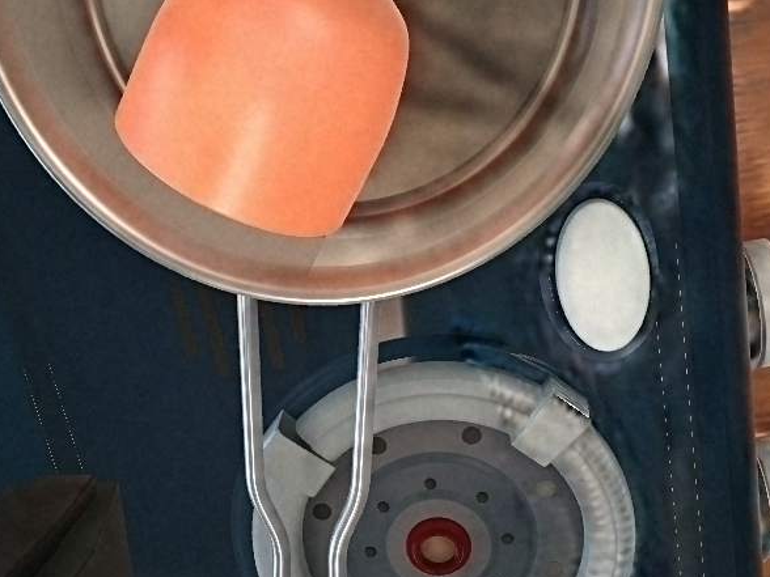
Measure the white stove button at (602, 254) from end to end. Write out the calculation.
Actual size ≈ 2.9 cm
Opposite edges: (602, 198), (602, 350)
Size in the image = 350 − 198 = 152 px
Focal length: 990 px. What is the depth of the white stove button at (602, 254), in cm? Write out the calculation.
Distance from the camera = focal length × actual size / size in the image = 990 × 2.9 / 152 = 18.9 cm
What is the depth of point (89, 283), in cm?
19.5
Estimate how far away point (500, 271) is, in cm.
19.1
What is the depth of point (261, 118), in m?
0.130
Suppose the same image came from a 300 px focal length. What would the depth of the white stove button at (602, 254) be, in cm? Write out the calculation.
Distance from the camera = focal length × actual size / size in the image = 300 × 2.9 / 152 = 5.7 cm
